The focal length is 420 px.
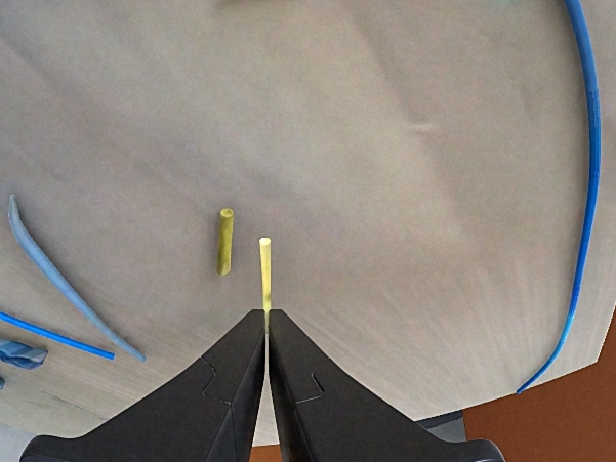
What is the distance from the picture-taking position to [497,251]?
13.8 cm

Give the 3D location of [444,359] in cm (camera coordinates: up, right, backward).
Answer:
(-7.1, 7.5, -21.4)

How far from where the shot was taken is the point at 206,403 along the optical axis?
0.213 ft

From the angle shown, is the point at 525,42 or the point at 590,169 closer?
the point at 525,42

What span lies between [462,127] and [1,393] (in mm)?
587

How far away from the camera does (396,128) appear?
96mm

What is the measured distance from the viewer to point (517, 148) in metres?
0.102

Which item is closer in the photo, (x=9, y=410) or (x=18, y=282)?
(x=18, y=282)

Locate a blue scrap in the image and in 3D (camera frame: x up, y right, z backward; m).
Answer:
(18, 350), at (-0.072, -0.161, -0.190)

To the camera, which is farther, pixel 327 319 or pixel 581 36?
pixel 327 319

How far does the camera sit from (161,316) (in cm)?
16.3

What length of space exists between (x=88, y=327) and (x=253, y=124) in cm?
14.0

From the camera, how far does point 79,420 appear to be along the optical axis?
469 mm

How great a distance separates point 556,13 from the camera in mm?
72

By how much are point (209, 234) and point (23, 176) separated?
6.0 cm

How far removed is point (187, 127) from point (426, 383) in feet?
0.728

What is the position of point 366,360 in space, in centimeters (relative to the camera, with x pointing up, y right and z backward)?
(-6.6, 3.0, -20.6)

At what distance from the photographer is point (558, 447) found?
3.489 ft
